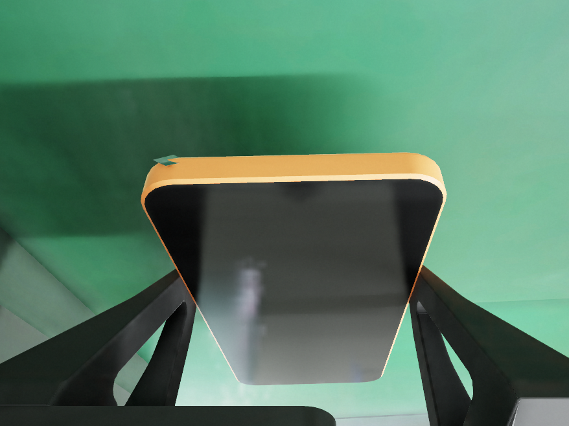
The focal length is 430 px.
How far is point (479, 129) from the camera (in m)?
0.149
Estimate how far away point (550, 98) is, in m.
0.140
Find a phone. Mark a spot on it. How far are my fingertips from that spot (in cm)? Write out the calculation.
Where the fingertips would meet: pixel (303, 275), depth ≈ 15.8 cm
Phone: pixel (323, 286), depth ≈ 14.6 cm
Forward = object depth - fingertip depth = 14.6 - 15.8 = -1.2 cm
Right of the fingertips ≈ 0.7 cm
Down from the fingertips ≈ 0.2 cm
Distance = √(forward² + right² + down²) = √((-1.2)² + 0.7² + 0.2²) = 1.4 cm
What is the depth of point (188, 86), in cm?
13.0
